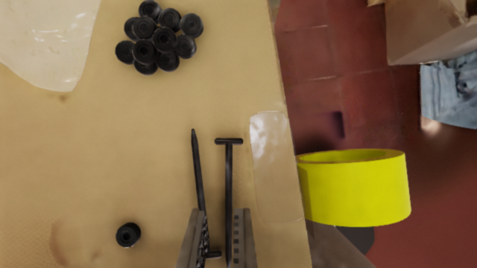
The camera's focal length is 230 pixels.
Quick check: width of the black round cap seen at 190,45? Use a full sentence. Edge to edge, the black round cap seen at 190,45 spans 13 mm.
